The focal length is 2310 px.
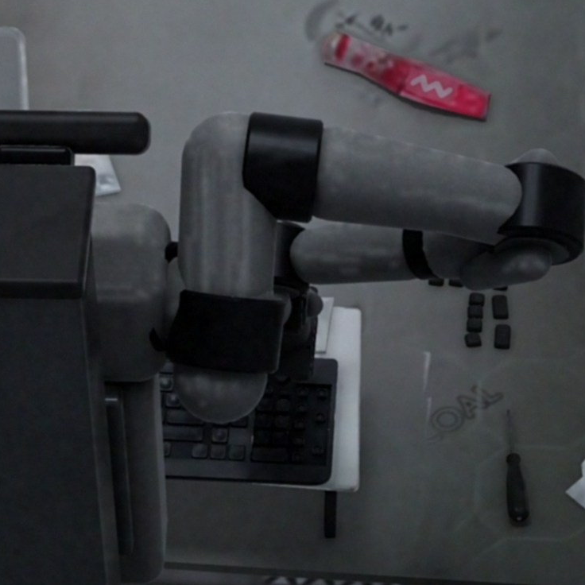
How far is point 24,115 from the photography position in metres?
1.819

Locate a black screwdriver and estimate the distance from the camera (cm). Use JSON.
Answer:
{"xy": [514, 490], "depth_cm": 248.3}

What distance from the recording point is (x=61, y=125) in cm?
181.7

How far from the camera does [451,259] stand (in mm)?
2025

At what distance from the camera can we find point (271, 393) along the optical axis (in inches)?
95.16

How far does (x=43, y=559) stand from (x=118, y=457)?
0.427 feet

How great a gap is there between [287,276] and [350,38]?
0.939 m

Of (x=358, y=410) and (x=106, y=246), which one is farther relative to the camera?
(x=358, y=410)

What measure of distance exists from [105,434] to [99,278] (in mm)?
131

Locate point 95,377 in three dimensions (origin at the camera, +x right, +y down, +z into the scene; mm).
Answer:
(-155, 68, 1827)

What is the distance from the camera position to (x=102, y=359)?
1952mm

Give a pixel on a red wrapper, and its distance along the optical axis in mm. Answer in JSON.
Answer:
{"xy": [454, 94], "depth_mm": 2919}

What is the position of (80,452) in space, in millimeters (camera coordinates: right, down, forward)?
(-167, 126, 1818)

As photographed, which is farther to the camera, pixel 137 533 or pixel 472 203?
pixel 137 533

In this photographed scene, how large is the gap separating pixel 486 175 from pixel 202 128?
241 mm

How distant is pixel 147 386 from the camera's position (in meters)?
1.993

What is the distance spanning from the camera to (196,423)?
7.864 feet

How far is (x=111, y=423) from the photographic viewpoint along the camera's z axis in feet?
6.483

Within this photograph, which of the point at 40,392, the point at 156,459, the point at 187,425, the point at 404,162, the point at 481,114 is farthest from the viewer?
the point at 481,114
